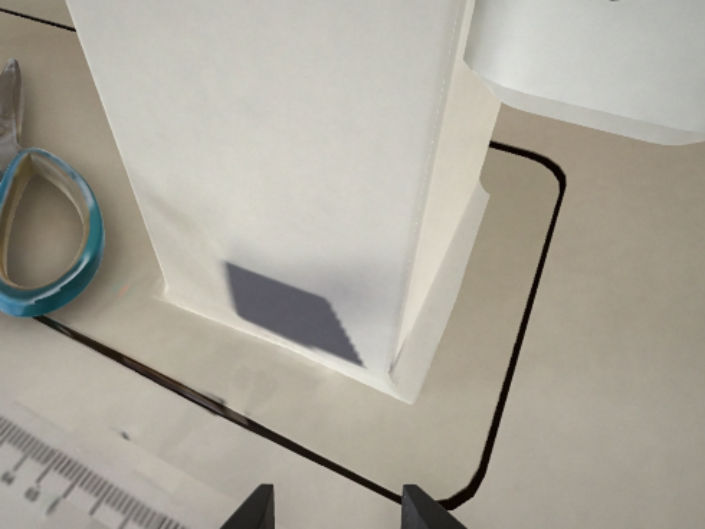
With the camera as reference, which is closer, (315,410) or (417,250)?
(417,250)

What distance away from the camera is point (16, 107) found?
10.28 inches

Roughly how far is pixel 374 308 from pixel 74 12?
3.98 inches

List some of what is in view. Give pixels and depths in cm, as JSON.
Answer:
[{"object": "blue handled scissors", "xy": [3, 150], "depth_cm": 23.4}]

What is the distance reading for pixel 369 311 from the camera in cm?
14.5

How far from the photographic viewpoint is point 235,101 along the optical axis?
109mm

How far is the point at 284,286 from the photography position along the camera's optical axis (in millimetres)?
154

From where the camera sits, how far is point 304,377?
177 millimetres

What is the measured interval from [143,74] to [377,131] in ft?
0.186

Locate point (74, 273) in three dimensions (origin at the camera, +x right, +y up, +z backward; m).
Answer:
(-0.103, -0.004, -0.185)

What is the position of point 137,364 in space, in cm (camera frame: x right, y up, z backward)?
(-7.6, -3.5, -17.9)

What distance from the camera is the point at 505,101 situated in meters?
0.097

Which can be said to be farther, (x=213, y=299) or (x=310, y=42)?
(x=213, y=299)

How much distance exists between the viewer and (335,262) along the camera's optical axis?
0.136 m

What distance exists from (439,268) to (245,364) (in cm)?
8.0

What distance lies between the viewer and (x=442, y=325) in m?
0.193

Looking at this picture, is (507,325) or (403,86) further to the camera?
(507,325)

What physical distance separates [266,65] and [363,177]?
30 millimetres
